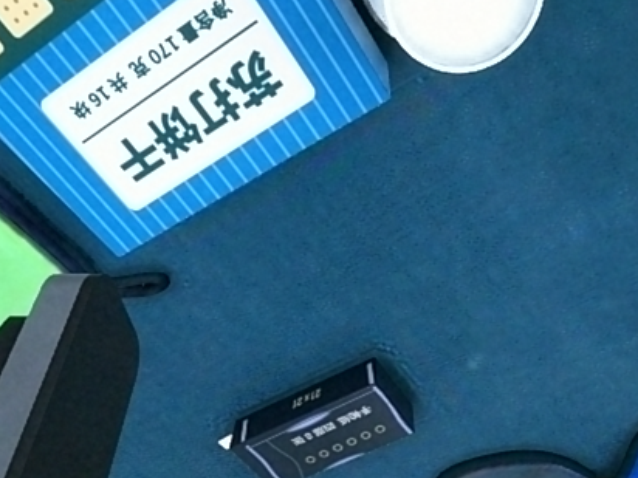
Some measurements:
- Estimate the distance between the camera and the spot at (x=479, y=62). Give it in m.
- approximately 0.216m
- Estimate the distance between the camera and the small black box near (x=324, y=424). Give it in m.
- approximately 0.409m
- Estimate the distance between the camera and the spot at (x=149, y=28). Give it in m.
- approximately 0.258m
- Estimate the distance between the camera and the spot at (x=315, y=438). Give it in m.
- approximately 0.416m
